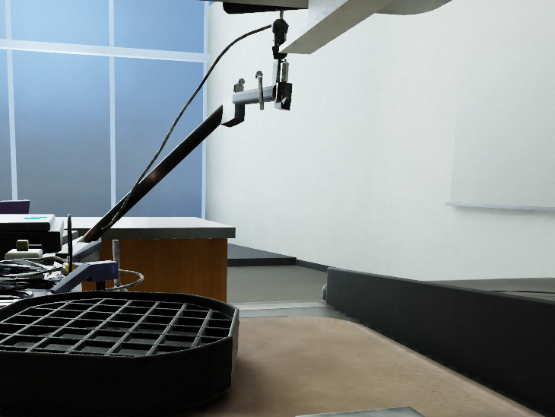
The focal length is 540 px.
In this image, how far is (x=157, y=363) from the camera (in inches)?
6.48

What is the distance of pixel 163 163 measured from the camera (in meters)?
1.101

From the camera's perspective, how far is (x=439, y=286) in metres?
0.264

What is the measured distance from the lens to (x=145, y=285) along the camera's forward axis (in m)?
1.855

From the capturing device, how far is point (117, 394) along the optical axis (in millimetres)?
161

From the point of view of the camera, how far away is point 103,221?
3.695 feet

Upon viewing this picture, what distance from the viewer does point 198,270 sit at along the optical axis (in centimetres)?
192.4

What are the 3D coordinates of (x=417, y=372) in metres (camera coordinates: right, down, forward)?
(0.057, 0.069, 0.232)

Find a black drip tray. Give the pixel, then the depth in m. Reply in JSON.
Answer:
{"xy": [212, 364], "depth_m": 0.180}

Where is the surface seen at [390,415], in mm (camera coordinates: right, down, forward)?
(28, 53, 138)

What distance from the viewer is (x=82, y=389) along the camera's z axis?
0.161m
